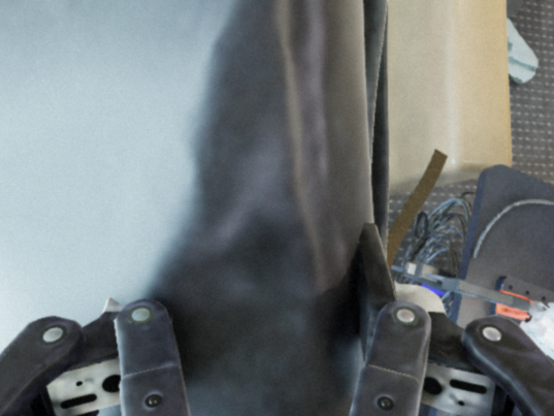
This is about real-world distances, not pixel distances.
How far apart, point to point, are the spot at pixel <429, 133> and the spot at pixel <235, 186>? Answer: 74.2 centimetres
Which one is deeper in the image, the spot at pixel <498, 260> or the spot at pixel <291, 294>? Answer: the spot at pixel <498, 260>
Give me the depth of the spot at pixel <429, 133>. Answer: 83.1 centimetres
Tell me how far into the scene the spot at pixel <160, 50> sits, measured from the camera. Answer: 13.3 centimetres
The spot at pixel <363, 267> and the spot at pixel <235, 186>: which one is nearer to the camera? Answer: the spot at pixel <235, 186>
